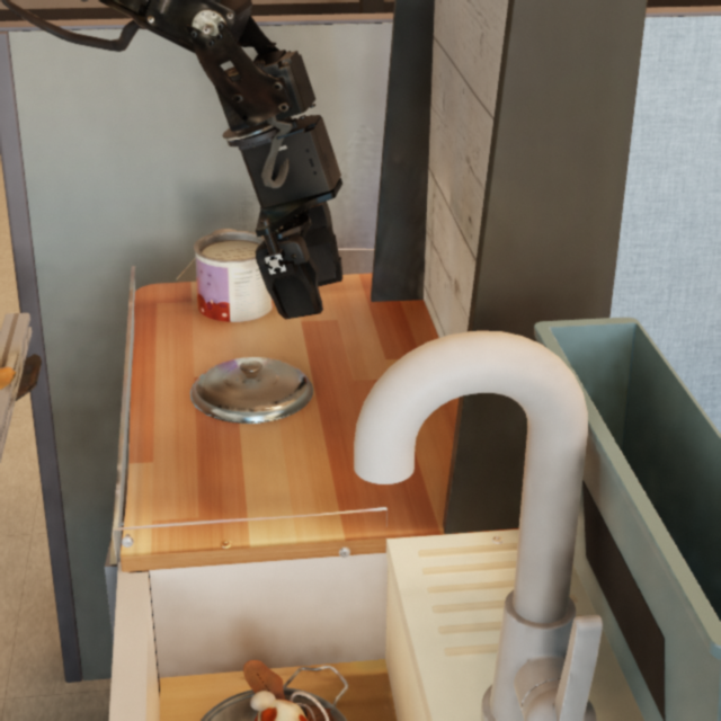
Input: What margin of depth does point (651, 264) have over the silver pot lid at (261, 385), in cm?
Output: 37.1 cm
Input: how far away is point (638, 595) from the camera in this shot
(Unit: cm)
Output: 54.1 cm
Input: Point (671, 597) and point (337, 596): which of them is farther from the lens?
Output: point (337, 596)
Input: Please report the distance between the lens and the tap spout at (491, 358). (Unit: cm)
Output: 52.0 cm
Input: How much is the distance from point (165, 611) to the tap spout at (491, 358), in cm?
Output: 34.7 cm
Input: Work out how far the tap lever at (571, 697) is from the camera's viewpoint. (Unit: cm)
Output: 54.9 cm
